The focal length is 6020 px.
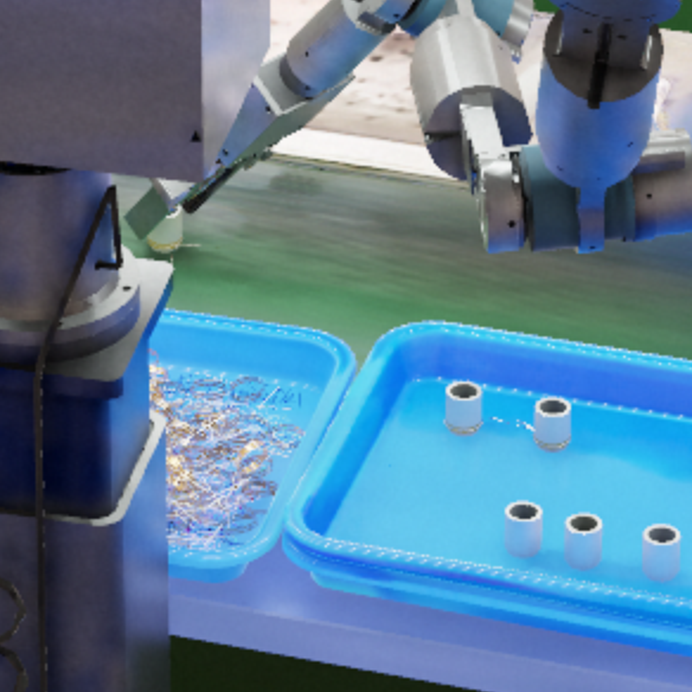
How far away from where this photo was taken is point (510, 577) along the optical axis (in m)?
3.975

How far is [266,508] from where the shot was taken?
4118 millimetres

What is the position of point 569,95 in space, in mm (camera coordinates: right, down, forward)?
(136, -152, 3670)

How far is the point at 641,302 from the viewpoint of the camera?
14.378 ft

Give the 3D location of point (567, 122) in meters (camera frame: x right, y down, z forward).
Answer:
(0.136, -0.138, 3.707)

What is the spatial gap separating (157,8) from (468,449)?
0.653 metres

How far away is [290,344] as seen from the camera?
4.249m

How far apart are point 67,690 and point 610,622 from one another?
361 mm

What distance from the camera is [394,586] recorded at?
399.9 centimetres

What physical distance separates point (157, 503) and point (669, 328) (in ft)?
1.810

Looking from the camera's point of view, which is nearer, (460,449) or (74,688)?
(74,688)

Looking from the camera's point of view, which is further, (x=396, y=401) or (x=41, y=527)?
(x=396, y=401)

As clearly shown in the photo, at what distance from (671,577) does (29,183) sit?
0.562 meters

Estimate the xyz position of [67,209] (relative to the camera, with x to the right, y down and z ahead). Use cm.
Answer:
(-17.4, -8.5, 376.2)

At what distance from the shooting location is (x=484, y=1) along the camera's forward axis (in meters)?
4.135

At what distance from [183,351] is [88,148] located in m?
0.612

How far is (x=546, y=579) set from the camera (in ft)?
13.032

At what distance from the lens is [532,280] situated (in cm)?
440.6

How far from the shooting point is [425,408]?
4.211 metres

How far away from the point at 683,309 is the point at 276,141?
0.324 meters
